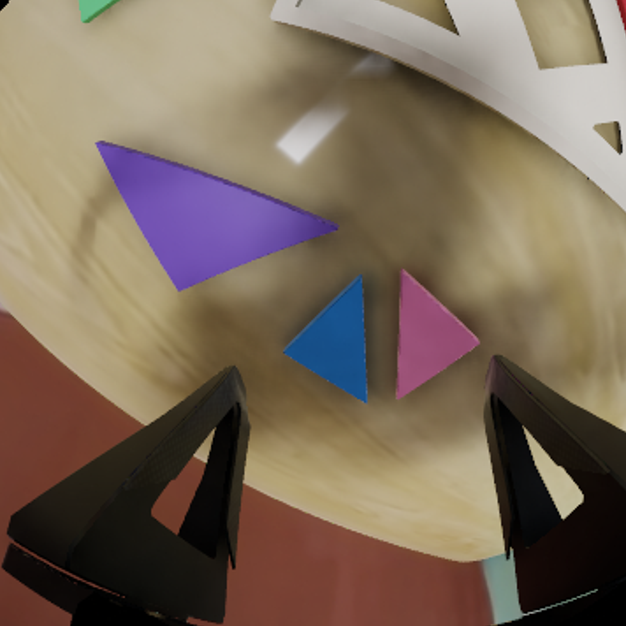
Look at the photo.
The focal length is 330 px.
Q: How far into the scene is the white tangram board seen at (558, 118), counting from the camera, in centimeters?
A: approx. 6.0 centimeters
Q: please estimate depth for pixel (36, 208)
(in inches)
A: approx. 3.8 inches
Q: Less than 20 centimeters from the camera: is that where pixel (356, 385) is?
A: yes
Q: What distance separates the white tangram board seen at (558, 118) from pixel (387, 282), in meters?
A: approx. 0.070 meters
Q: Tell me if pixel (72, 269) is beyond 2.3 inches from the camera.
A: yes
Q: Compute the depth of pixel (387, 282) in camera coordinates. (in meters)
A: approx. 0.100 meters
